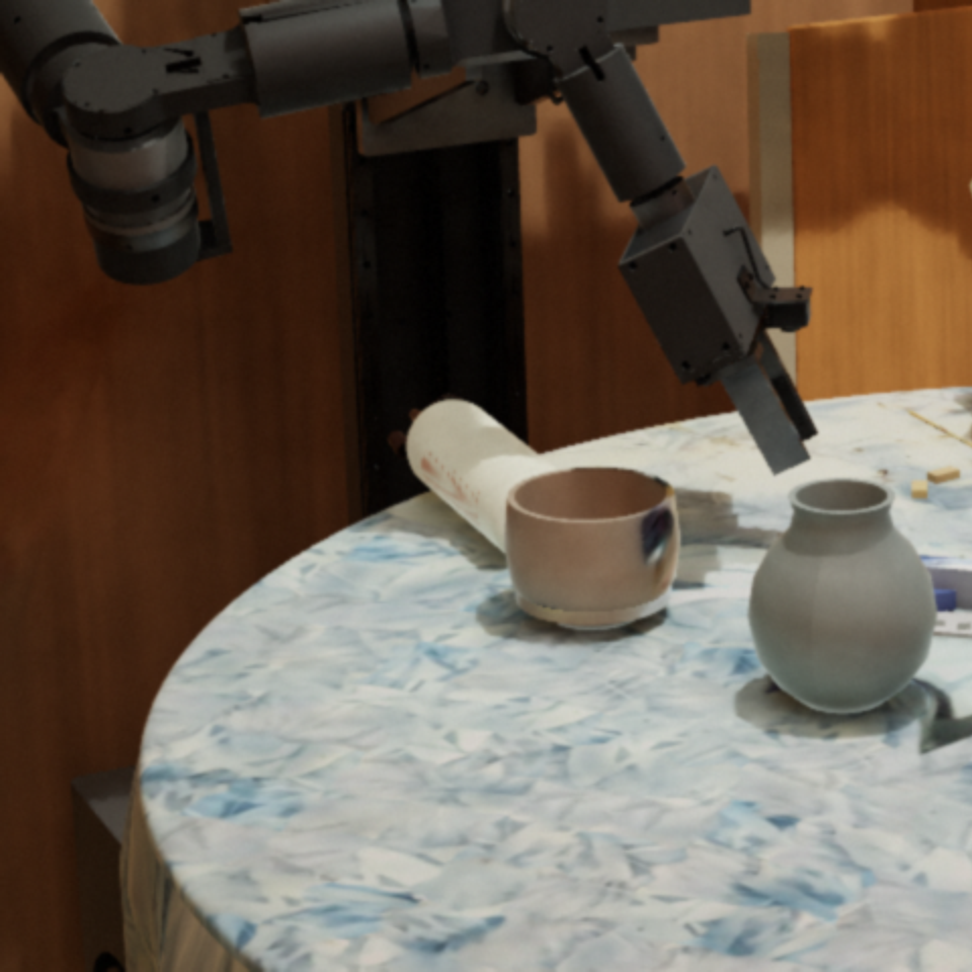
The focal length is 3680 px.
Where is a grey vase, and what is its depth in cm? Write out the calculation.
Position in the image: (808, 598)
Endpoints: (842, 477), (842, 712)
Size in the image = 712 − 477 = 235 px
Physical size ≈ 13.1 cm
Depth = focal length × physical size / size in the image = 3680 × 13.1 / 235 = 205.1 cm
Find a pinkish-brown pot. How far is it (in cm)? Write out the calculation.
Position in the image: (574, 543)
Endpoints: (504, 548), (679, 548)
Size in the image = 679 − 504 = 175 px
Physical size ≈ 10.3 cm
Depth = focal length × physical size / size in the image = 3680 × 10.3 / 175 = 216.6 cm
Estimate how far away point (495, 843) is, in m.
1.896
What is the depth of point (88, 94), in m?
2.177
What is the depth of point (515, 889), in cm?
184.3
